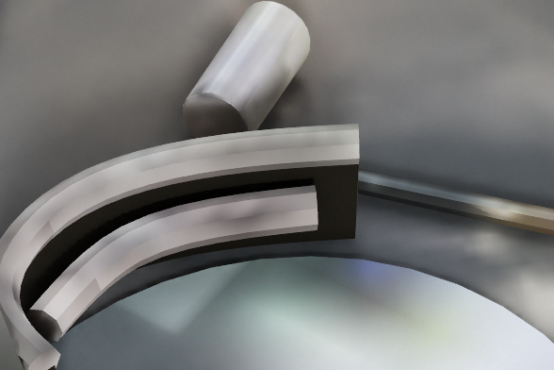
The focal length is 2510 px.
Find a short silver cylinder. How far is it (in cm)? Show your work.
Pixel: (257, 75)
Opposite edges: (215, 54), (278, 98)
Span in pixels = sqrt((278 - 215)^2 + (98 - 54)^2) = 77 px
True span: about 1.8 cm
Depth = focal length * true span / span in pixels = 2510 * 1.8 / 77 = 58.7 cm
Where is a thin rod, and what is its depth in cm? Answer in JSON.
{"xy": [439, 196], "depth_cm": 57.5}
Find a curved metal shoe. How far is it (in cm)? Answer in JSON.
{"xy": [207, 196], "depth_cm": 56.6}
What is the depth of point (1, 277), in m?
0.54
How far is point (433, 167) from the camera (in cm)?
59.0
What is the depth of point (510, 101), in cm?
60.2
